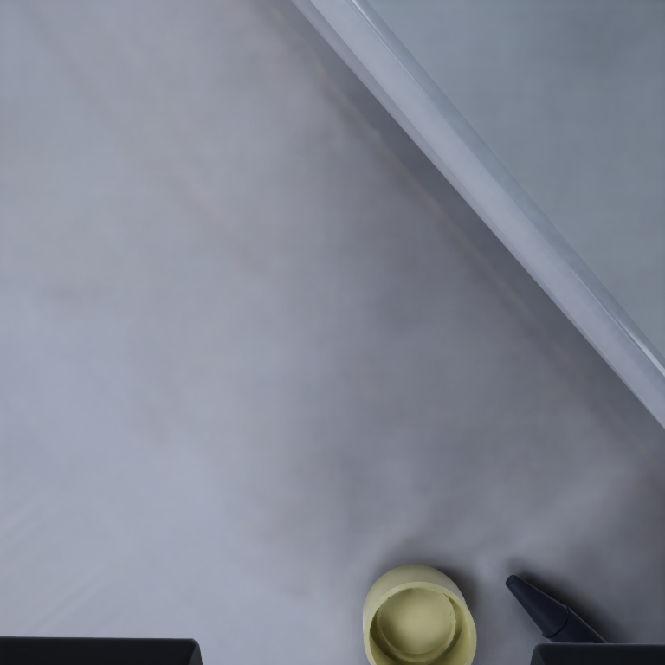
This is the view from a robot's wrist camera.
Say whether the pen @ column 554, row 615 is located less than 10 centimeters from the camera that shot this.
No
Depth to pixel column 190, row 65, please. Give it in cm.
17.5
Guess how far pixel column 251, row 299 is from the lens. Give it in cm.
17.3
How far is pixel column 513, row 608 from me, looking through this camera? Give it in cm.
17.0
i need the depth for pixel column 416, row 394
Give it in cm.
17.1
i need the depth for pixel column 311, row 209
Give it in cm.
17.3
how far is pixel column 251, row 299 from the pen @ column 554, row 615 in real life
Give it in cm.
12.5
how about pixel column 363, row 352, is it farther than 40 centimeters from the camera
No
